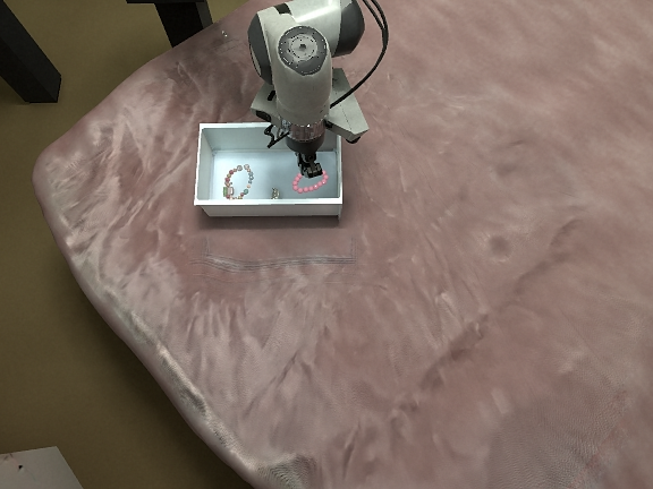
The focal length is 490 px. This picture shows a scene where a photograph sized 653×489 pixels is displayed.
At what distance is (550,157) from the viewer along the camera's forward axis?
1086mm

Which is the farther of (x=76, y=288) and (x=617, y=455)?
(x=76, y=288)

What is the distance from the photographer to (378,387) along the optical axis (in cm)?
93.0

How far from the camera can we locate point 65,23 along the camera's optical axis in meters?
1.85

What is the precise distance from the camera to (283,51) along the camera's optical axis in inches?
26.39

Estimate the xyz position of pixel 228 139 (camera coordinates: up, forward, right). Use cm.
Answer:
(22.6, 105.0, -21.2)

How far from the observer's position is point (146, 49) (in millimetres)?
1814

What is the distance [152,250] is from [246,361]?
305 millimetres

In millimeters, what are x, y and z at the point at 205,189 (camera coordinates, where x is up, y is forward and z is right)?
(116, 1026, -256)

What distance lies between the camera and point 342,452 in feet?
2.91

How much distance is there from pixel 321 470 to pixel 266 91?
671mm

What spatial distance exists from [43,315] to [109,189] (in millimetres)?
699

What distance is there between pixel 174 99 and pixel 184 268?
410 millimetres

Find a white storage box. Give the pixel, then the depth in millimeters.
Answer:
(214, 166), 1081 millimeters

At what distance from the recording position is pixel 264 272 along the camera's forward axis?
1000 mm

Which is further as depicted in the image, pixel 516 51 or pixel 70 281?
pixel 70 281

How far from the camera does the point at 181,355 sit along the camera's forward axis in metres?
0.95

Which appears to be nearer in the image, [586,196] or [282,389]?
[282,389]
